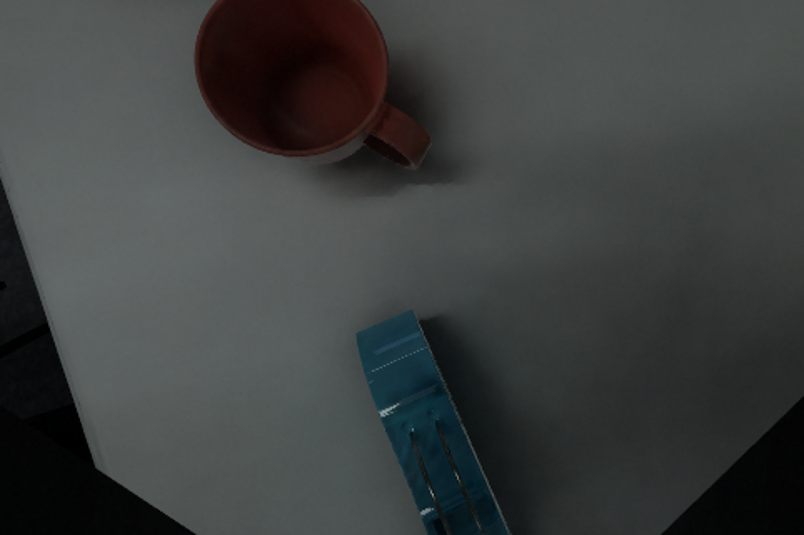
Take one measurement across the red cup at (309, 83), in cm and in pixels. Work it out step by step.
Physical size ≈ 5.6 cm
Endpoints: (221, 124), (386, 48)
Size in pixels = √((386 - 221)² + (124 - 48)²) = 182 px
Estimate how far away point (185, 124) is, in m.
0.190
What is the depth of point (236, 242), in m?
0.190
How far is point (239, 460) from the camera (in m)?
0.186
